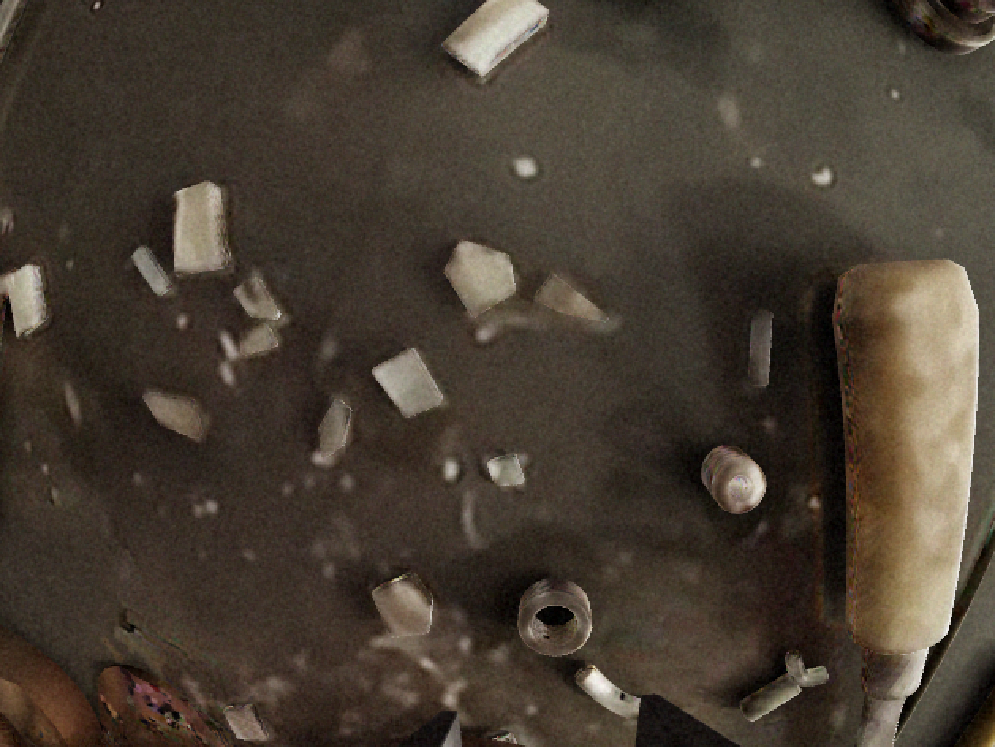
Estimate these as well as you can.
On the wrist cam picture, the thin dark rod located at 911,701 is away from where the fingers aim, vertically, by 3.6 centimetres down.
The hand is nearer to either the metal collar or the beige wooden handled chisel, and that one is the metal collar.
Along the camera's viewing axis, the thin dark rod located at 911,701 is 14.0 centimetres out.
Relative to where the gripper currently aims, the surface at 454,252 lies 1.8 centimetres left and 7.9 centimetres up.
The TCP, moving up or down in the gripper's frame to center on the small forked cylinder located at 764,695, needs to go 2.4 centimetres down.
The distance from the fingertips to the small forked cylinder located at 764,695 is 7.2 centimetres.
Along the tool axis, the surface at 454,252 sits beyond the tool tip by 4.0 centimetres.
